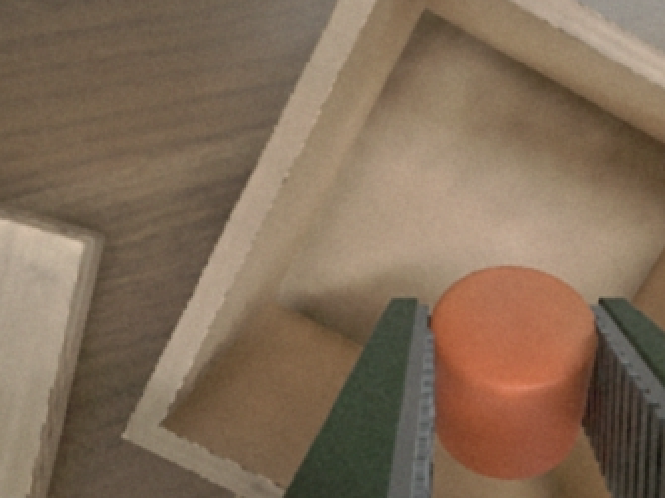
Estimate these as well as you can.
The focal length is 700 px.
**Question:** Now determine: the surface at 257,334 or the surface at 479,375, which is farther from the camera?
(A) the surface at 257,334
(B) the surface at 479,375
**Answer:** A

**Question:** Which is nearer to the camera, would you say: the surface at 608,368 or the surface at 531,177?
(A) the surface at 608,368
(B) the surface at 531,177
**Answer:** A

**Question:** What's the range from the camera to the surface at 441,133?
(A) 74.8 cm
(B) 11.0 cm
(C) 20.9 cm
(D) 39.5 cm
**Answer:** C

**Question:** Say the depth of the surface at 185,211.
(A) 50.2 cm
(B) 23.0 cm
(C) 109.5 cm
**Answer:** B

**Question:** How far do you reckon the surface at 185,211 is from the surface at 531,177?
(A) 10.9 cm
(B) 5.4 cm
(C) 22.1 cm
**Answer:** A

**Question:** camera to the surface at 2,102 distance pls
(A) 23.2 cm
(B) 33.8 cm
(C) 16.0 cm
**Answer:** A

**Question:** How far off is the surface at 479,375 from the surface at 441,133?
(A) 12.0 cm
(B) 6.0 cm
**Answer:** A

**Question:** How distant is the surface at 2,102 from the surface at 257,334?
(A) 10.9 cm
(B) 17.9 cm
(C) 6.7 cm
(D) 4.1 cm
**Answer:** A

